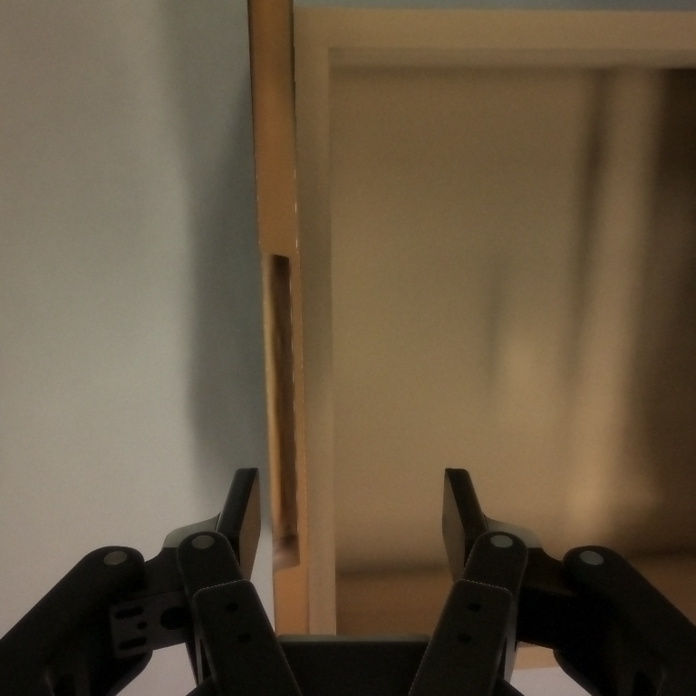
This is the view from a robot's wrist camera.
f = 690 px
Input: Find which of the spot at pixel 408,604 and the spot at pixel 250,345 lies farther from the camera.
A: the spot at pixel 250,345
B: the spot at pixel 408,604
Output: A: the spot at pixel 250,345
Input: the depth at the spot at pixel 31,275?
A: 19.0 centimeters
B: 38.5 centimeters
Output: B: 38.5 centimeters
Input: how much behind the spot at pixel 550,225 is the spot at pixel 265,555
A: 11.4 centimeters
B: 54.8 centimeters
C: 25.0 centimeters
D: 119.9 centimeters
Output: A: 11.4 centimeters
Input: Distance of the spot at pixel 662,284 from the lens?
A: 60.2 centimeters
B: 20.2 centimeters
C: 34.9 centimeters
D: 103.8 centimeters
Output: C: 34.9 centimeters
